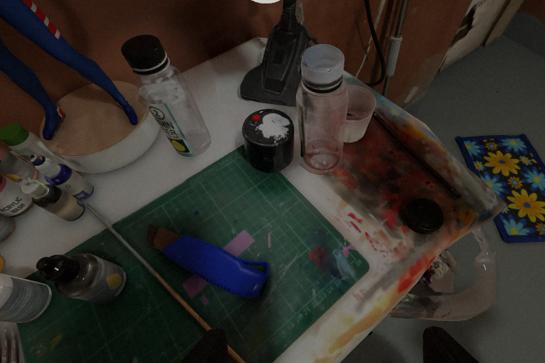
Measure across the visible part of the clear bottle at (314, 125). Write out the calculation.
Actual span ≈ 5.0 cm
Opposite edges: (298, 125), (345, 125)
Span in the image = 345 - 298 = 47 px
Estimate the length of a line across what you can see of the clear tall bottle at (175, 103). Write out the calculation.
Actual span ≈ 4.8 cm
Opposite edges: (152, 115), (192, 95)
Span in the image = sqrt((192 - 152)^2 + (115 - 95)^2) = 45 px
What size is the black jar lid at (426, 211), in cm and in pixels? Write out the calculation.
Actual span ≈ 4.2 cm
Opposite edges: (410, 228), (436, 202)
Span in the image = sqrt((436 - 410)^2 + (228 - 202)^2) = 37 px
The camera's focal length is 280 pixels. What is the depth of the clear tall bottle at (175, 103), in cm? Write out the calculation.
Depth = focal length * actual span / span in the image = 280 * 4.8 / 45 = 29.9 cm
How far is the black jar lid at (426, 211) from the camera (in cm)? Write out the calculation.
Depth = focal length * actual span / span in the image = 280 * 4.2 / 37 = 31.8 cm
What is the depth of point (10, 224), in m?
0.31
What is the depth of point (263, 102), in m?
0.41
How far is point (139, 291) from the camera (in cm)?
27.7
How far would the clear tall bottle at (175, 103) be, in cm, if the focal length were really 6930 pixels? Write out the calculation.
Depth = focal length * actual span / span in the image = 6930 * 4.8 / 45 = 739.2 cm
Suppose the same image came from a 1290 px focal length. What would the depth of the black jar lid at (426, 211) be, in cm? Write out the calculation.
Depth = focal length * actual span / span in the image = 1290 * 4.2 / 37 = 146.4 cm
